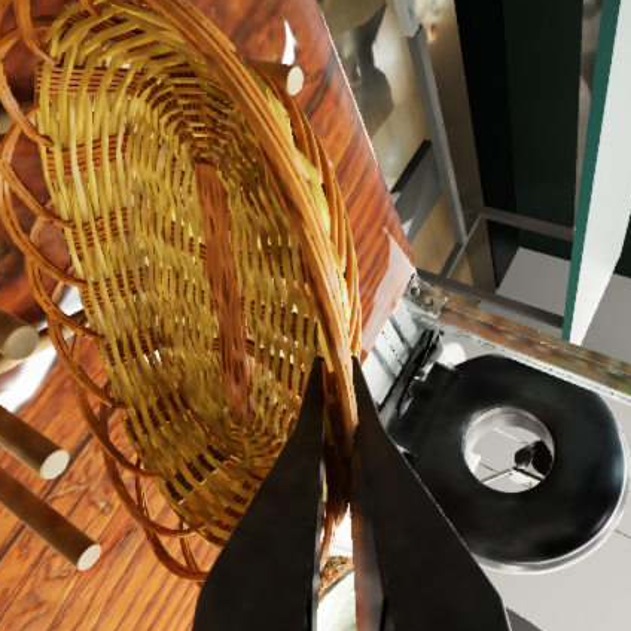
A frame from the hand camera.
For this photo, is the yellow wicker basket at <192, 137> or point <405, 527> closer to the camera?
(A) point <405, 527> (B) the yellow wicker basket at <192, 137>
A
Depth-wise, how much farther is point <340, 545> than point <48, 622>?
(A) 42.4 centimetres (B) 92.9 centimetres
A
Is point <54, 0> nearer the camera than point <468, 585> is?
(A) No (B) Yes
A
